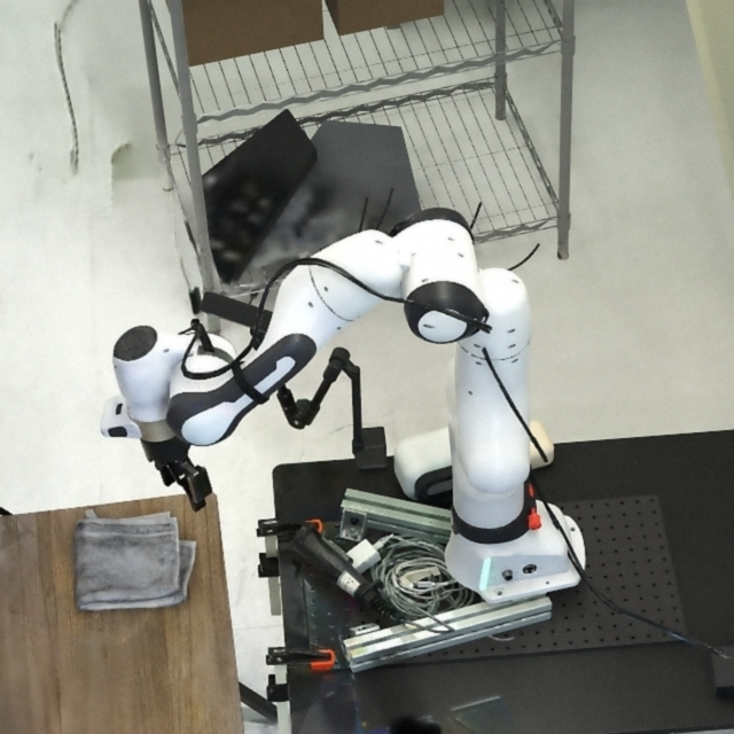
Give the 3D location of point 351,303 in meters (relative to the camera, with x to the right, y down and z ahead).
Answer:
(-0.022, -0.090, 3.848)

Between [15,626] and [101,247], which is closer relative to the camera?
[15,626]

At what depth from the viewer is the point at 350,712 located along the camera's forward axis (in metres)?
4.264

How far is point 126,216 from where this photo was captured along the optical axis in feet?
19.763

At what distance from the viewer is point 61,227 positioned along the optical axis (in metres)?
6.007

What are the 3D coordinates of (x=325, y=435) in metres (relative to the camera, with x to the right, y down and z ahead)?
(-0.086, 0.140, 5.581)

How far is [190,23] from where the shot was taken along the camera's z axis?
17.472ft

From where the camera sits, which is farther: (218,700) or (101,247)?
(101,247)

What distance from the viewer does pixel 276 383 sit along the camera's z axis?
3.899m

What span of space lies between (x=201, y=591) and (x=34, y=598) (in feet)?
0.892

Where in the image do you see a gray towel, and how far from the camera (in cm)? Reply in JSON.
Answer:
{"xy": [163, 563], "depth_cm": 445.7}

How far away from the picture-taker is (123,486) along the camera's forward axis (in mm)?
5508

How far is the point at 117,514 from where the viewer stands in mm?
4554

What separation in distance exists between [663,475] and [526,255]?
1401 millimetres

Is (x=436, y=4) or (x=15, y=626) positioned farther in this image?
(x=436, y=4)

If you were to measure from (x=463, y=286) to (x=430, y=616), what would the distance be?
2.194 feet

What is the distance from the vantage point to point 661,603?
437.9 centimetres

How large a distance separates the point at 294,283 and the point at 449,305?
23.6 cm
